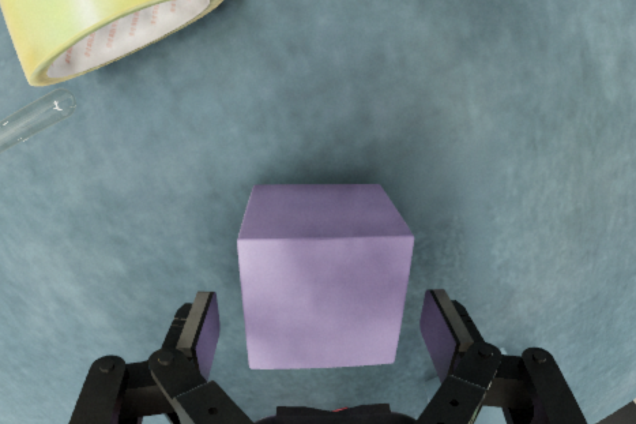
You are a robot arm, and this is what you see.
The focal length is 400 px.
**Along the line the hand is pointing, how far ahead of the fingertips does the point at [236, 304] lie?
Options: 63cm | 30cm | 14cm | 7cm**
7cm

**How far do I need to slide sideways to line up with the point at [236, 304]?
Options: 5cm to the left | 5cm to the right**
5cm to the left

